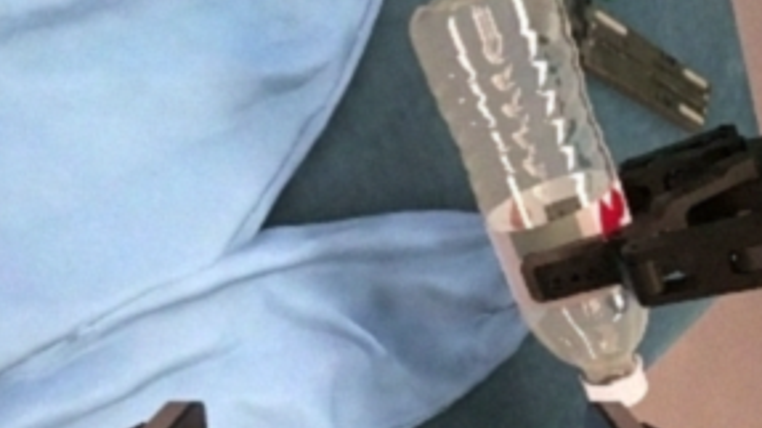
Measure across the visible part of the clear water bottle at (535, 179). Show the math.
True size ≈ 6.0 cm
Edges: (477, 199), (610, 155)
Size in the image = √((610 - 477)² + (199 - 155)²) = 140 px
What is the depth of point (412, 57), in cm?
47.7
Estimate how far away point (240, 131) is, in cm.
38.1
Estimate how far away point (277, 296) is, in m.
0.397
